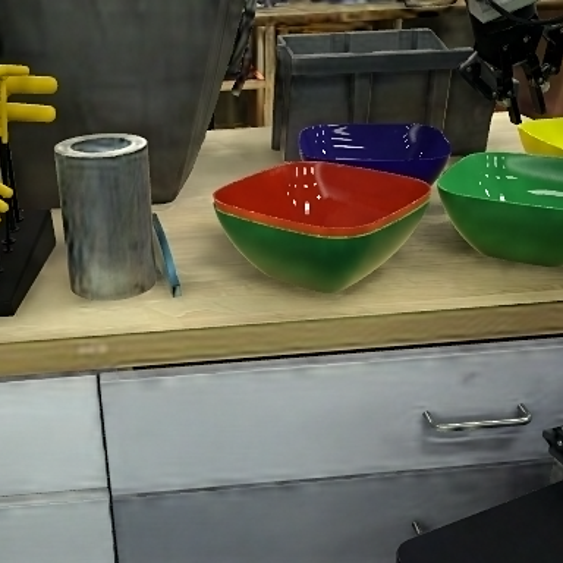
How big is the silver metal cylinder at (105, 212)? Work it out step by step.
Actual size ≈ 17.9 cm
Edges: (100, 133), (111, 300)
Size in the image = √((111 - 100)² + (300 - 133)²) = 167 px
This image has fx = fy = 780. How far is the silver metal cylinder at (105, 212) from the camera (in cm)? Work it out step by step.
Depth = focal length · actual size / size in the image = 780 · 17.9 / 167 = 83.6 cm
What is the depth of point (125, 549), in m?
0.859
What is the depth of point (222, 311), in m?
0.791
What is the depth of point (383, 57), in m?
1.162
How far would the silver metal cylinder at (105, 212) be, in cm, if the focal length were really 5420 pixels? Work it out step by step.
Depth = focal length · actual size / size in the image = 5420 · 17.9 / 167 = 580.9 cm
